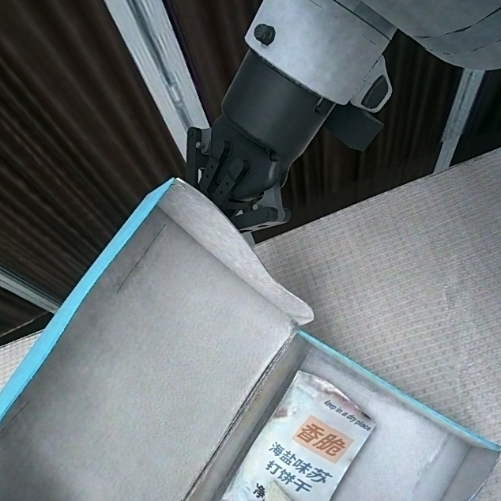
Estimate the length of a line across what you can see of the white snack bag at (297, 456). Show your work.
True size ~ 9.4 cm
Edges: (259, 434), (339, 481)
Size in pixels = sqrt((339 - 259)**2 + (481 - 434)**2) = 93 px
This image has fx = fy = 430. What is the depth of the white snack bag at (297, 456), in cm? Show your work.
Distance = focal length * true size / size in pixels = 430 * 9.4 / 93 = 43.5 cm
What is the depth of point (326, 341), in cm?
52.4
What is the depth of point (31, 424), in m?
0.345
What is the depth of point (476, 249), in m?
0.512
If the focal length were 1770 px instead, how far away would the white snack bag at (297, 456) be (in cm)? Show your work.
Distance = focal length * true size / size in pixels = 1770 * 9.4 / 93 = 178.9 cm
